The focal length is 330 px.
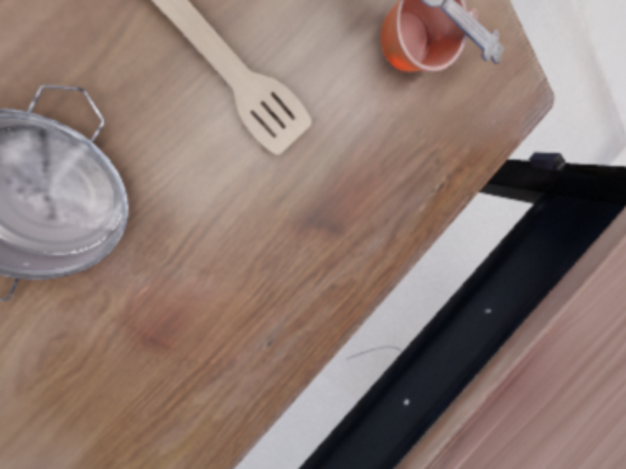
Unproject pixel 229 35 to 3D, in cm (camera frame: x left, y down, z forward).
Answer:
(5.4, -13.8, 24.5)

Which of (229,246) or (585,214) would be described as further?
(585,214)

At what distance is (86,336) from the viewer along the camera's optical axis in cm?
27.5

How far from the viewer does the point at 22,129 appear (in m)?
0.23

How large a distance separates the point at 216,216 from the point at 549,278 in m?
0.41

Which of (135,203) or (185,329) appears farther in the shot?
(185,329)

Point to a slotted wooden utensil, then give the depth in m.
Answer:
[251,84], 0.247 m

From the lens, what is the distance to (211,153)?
0.859 feet

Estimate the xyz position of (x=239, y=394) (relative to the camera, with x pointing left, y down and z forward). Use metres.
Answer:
(0.065, 0.153, 0.320)

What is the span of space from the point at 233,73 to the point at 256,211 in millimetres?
100

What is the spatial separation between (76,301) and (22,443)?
12.7cm

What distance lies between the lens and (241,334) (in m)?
0.30

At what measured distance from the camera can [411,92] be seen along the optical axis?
11.17 inches

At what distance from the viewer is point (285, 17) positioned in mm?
249

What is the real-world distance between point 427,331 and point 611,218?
0.29 metres

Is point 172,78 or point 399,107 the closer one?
point 172,78

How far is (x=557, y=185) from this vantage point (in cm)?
47.4

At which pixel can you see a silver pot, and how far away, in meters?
[56, 218], 0.250 meters

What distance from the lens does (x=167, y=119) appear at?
25.0cm
